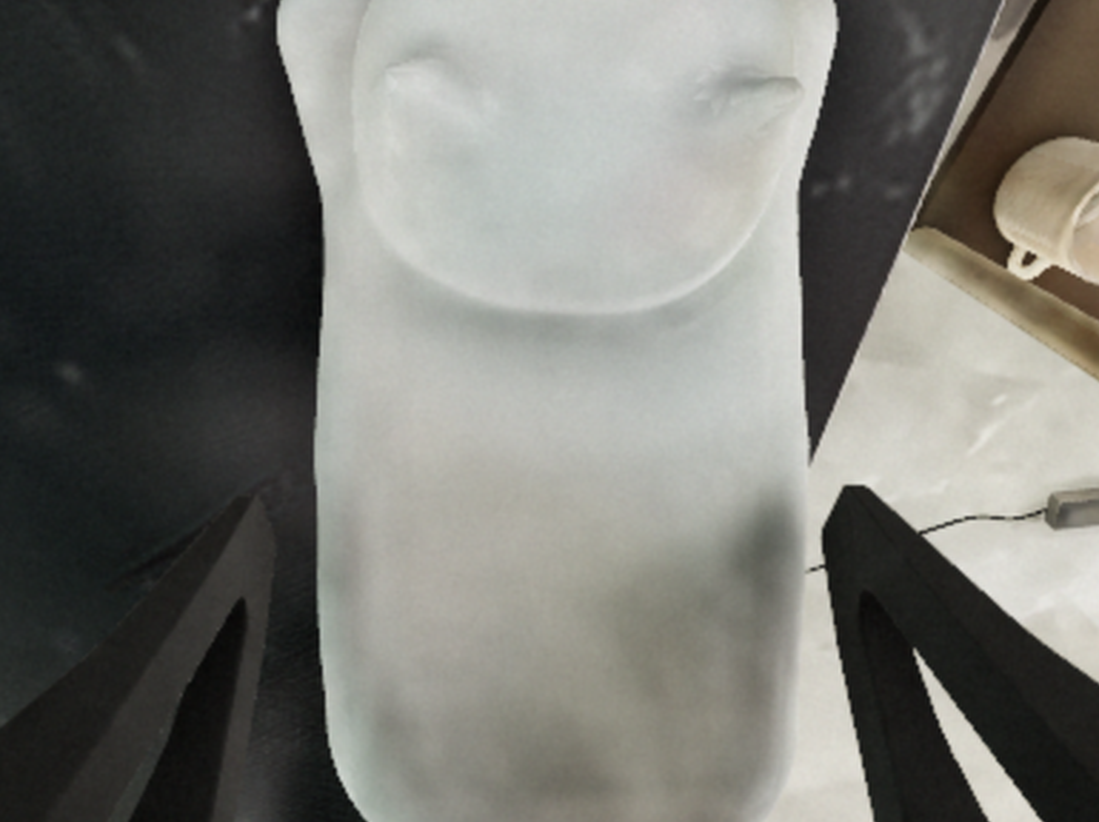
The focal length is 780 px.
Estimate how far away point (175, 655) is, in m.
0.09
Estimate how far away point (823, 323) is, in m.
0.17
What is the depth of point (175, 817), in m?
0.10
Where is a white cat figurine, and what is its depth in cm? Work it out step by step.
Pixel: (646, 401)
Endpoints: (317, 381), (802, 381)
Apparent size = 802 − 317 = 485 px
True size ≈ 7.9 cm
Distance = focal length × true size ÷ apparent size = 780 × 7.9 ÷ 485 = 12.7 cm
